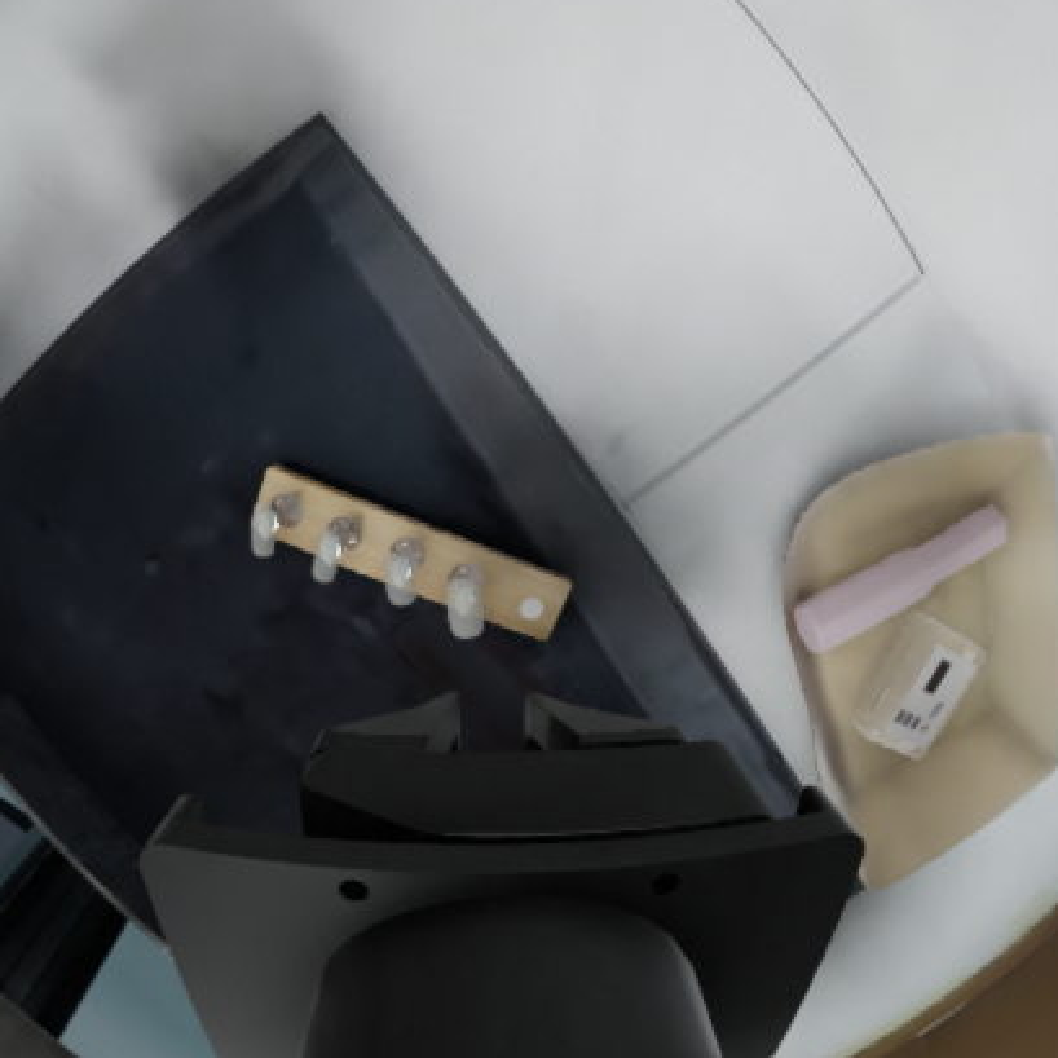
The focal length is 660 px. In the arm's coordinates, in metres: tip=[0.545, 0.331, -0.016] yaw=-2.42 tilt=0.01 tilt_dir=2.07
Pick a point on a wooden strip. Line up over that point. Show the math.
Wooden strip: pixel (518, 588)
Going straight down, the gripper lands at: (488, 629)
Offset right in the picture: about 0.010 m
Offset up in the picture: about 0.019 m
Picture right, in the arm's axes = (cos(yaw), sin(yaw)) = (cos(-2.42), sin(-2.42)) = (-0.751, -0.661)
Picture up, in the arm's axes = (-sin(yaw), cos(yaw)) = (0.661, -0.751)
Move = offset right * picture right + offset up * picture up = 0.010 * (-0.751, -0.661) + 0.019 * (0.661, -0.751) = (0.005, -0.021) m
Target = tip + move = (0.545, 0.331) + (0.005, -0.021) = (0.550, 0.310) m
Length of the move = sqrt(0.005^2 + (-0.021)^2) = 0.022 m
Lined up before moving (within 0.02 m)? 0.022 >= 0.02, so no
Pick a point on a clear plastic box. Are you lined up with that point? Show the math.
Clear plastic box: pixel (898, 707)
Going straight down, the gripper lands at: (488, 629)
Offset right in the picture: about 0.168 m
Offset up in the picture: about -0.036 m
Picture right, in the arm's axes = (cos(yaw), sin(yaw)) = (cos(-2.42), sin(-2.42)) = (-0.751, -0.661)
Picture up, in the arm's axes = (-sin(yaw), cos(yaw)) = (0.661, -0.751)
Move = offset right * picture right + offset up * picture up = 0.168 * (-0.751, -0.661) + (-0.036) * (0.661, -0.751) = (-0.150, -0.084) m
Target = tip + move = (0.545, 0.331) + (-0.150, -0.084) = (0.395, 0.247) m
Length of the move = sqrt((-0.150)^2 + (-0.084)^2) = 0.172 m
Lined up (within 0.02 m)? 0.172 >= 0.02, so no
